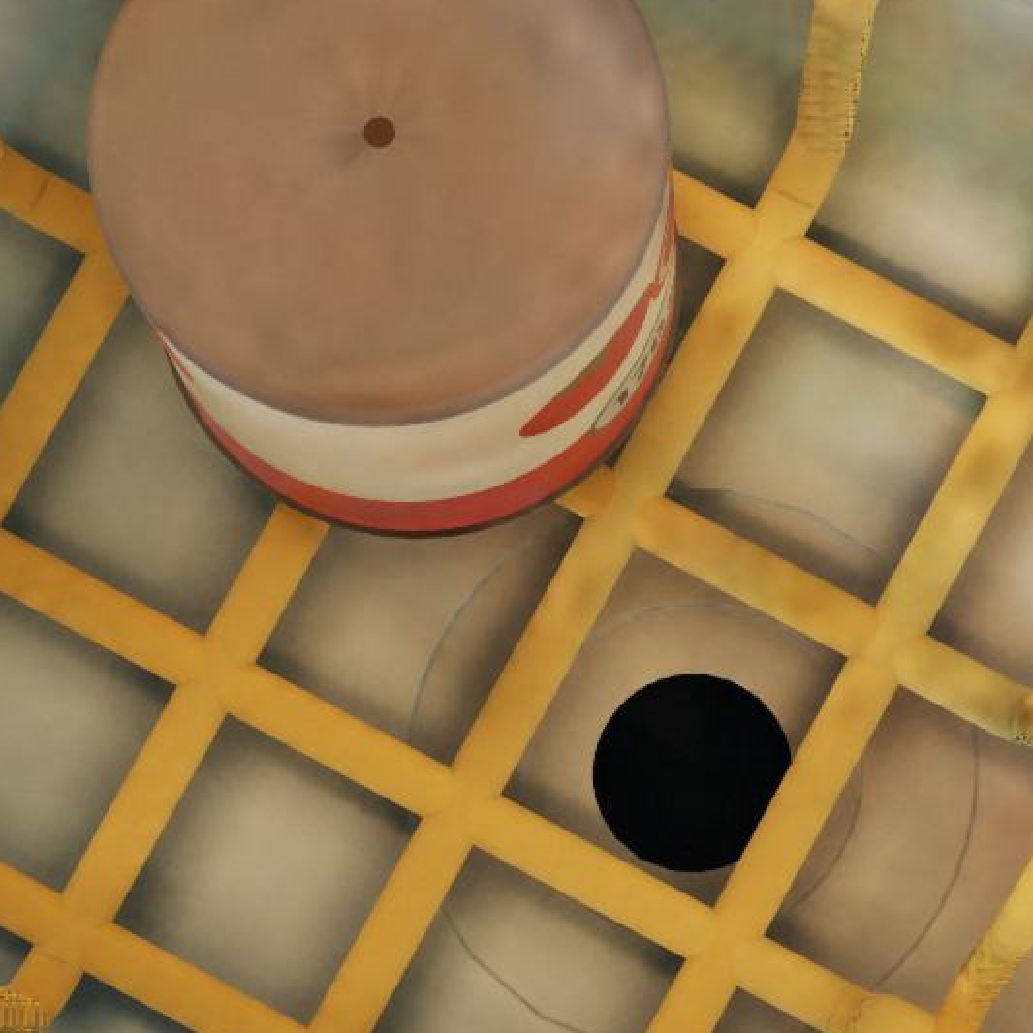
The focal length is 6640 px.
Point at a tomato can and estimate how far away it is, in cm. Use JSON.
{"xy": [270, 188], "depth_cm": 51.5}
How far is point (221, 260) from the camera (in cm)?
51.4
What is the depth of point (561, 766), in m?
0.58
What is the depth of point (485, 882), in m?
0.57
